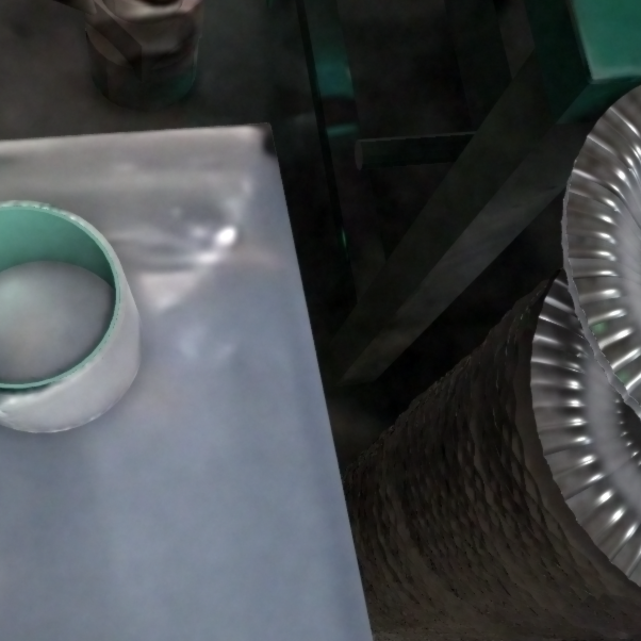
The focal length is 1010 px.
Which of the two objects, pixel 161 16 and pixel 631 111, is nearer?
pixel 631 111

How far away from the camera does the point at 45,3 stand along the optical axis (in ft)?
4.351

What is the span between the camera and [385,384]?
1237 millimetres

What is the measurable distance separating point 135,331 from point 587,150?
234 millimetres

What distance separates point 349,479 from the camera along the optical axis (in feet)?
3.331

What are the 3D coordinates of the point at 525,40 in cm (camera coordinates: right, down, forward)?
(29.2, -39.9, 143.0)

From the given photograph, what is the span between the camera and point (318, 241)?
50.47 inches

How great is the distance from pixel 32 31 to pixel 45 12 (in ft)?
0.112

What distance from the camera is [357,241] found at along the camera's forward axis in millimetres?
1115

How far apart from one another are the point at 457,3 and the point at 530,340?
0.690m

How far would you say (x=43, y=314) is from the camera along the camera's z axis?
421mm

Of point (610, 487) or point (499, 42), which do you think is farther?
point (499, 42)

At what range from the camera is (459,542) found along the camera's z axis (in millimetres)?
644

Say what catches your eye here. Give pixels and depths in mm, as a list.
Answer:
- chunky metal fitting [157, 40]: 1162 mm
- short open cylinder [9, 223]: 397 mm

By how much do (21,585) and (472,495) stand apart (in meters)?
0.290

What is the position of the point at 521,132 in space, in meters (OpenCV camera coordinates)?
(0.124, -0.116, 0.622)

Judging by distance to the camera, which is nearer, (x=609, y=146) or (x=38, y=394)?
(x=38, y=394)

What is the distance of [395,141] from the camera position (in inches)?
41.10
